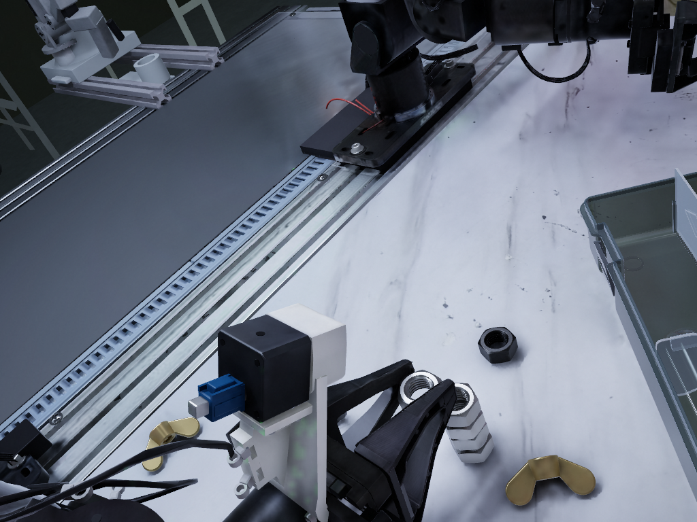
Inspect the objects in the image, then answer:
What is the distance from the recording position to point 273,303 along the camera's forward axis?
1.864ft

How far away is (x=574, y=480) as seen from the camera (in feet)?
1.170

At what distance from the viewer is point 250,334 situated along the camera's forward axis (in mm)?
250

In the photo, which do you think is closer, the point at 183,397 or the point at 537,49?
the point at 183,397

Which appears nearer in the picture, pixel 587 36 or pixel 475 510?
pixel 475 510

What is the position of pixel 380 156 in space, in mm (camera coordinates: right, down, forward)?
(34, -109, 661)

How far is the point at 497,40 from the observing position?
527mm

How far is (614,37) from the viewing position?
1.632ft

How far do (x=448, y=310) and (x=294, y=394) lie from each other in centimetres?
26.1

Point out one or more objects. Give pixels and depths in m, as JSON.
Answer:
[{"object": "brass nut", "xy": [176, 427], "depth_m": 0.480}, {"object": "silver nut", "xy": [458, 435], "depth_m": 0.375}]

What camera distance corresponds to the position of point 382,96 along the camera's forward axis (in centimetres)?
68.9

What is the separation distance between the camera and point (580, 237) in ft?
1.665

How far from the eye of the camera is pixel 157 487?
253mm

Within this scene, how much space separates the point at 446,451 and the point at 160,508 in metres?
0.203

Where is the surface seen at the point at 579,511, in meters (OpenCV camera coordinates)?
(0.128, 0.139, 0.351)

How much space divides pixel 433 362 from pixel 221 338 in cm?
24.0

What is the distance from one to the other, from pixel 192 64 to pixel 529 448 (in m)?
0.937

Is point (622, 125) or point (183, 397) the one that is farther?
point (622, 125)
